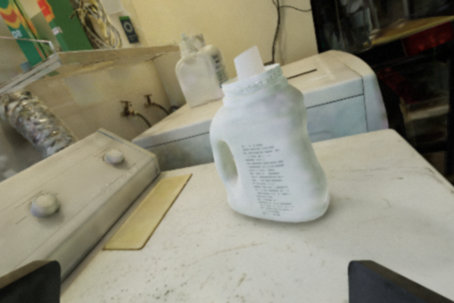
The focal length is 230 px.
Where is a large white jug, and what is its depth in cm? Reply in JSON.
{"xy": [202, 84], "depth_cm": 85.4}
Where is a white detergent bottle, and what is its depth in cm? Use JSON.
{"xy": [268, 121], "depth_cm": 23.6}
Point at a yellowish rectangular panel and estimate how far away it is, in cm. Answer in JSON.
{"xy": [136, 223], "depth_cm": 42.7}
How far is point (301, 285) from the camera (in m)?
0.220
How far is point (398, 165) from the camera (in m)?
0.315
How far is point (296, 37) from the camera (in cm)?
112.8
